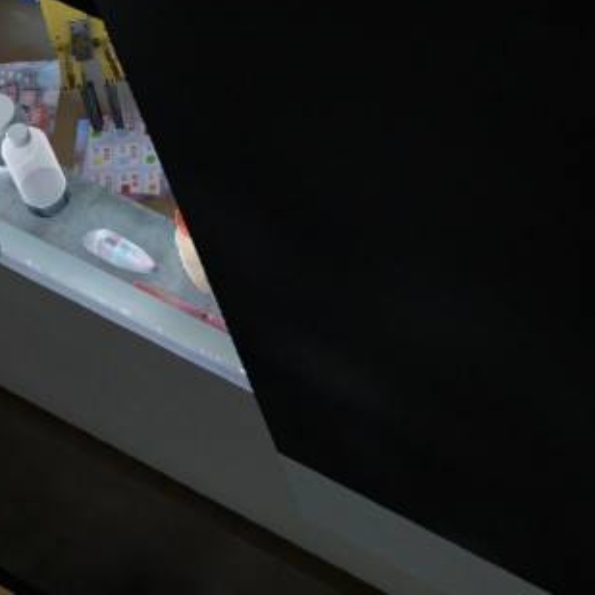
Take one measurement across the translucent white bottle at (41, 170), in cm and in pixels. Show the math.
True size ≈ 5.7 cm
Opposite edges: (15, 183), (57, 163)
Size in pixels = √((57 − 15)² + (183 − 163)²) = 47 px
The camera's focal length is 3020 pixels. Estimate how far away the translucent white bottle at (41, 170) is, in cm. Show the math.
Distance from the camera = focal length × true size ÷ size in pixels = 3020 × 5.7 ÷ 47 = 366.3 cm
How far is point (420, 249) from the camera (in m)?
2.65
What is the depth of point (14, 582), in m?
4.57
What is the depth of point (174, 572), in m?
4.47
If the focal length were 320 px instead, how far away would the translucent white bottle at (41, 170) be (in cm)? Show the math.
Distance from the camera = focal length × true size ÷ size in pixels = 320 × 5.7 ÷ 47 = 38.8 cm
